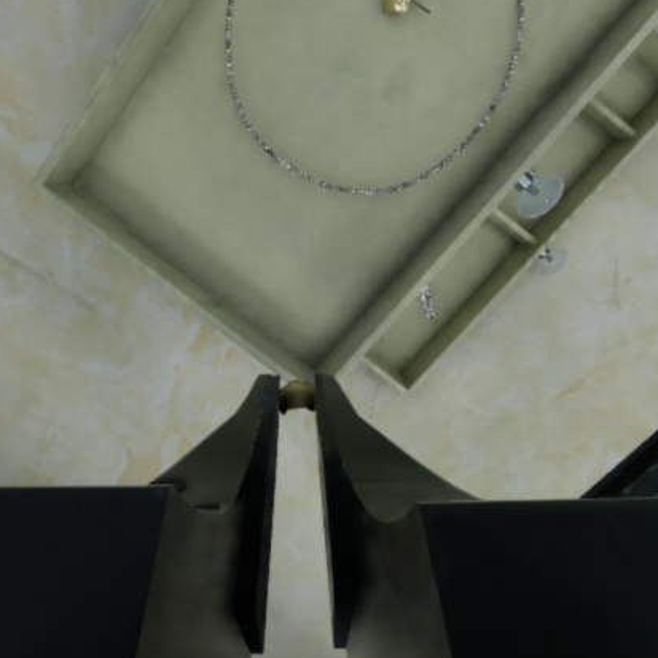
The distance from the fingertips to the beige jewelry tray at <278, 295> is 7.8 cm.
